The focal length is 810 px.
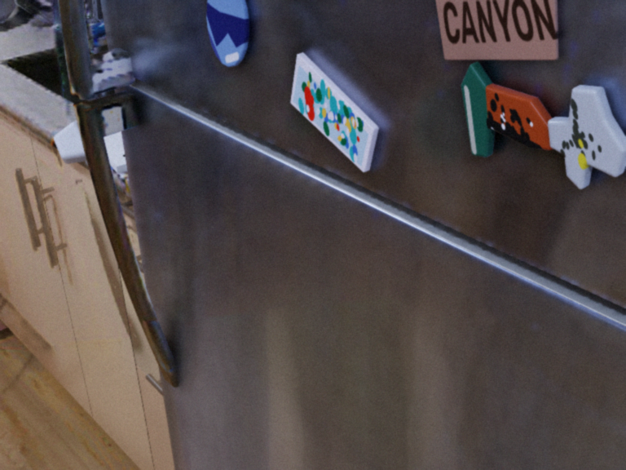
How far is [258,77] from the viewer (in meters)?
0.685

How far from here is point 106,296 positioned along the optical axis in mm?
1575

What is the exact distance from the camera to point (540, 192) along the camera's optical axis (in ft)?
1.658

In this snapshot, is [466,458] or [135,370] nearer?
[466,458]

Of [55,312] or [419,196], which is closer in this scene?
[419,196]

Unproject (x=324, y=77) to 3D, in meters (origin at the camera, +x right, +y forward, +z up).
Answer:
(0.008, 0.613, 0.120)

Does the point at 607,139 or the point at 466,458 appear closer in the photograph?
the point at 607,139

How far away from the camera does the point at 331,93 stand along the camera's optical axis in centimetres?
61.0

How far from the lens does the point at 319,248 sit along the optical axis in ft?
2.325

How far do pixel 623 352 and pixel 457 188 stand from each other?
0.151m

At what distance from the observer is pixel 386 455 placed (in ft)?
2.458

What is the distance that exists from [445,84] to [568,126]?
0.099 meters

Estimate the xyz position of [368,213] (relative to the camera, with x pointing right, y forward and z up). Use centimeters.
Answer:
(4.4, 64.0, 1.7)

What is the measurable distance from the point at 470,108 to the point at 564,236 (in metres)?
0.099

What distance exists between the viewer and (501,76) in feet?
1.623

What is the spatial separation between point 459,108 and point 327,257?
0.220 meters

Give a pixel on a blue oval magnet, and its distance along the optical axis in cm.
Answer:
(221, 28), 69.0 cm

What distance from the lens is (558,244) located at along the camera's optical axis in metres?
0.510

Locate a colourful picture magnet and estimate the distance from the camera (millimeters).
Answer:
(340, 118), 613 millimeters
